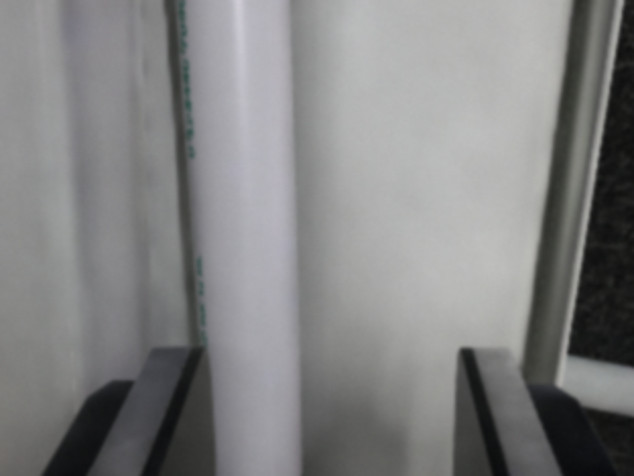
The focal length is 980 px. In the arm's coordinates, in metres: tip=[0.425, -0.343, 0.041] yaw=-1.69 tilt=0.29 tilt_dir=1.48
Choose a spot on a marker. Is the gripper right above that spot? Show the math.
Marker: pixel (242, 31)
Spot straight below the gripper: (416, 285)
Gap right in the picture ≈ -0.023 m
Gap up in the picture ≈ 0.043 m
Picture right, in the arm's axes = (cos(yaw), sin(yaw)) = (cos(-1.69), sin(-1.69)) = (-0.119, -0.993)
Picture up, in the arm's axes = (-sin(yaw), cos(yaw)) = (0.993, -0.119)
Move = gap right × picture right + gap up × picture up = -0.023 × (-0.119, -0.993) + 0.043 × (0.993, -0.119) = (0.045, 0.018) m
New position = tip + move = (0.425, -0.343) + (0.045, 0.018) = (0.470, -0.325) m
Length of the move = √(0.045² + 0.018²) = 0.048 m
Lined up (within 0.02 m)? 0.048 ≥ 0.02, so no
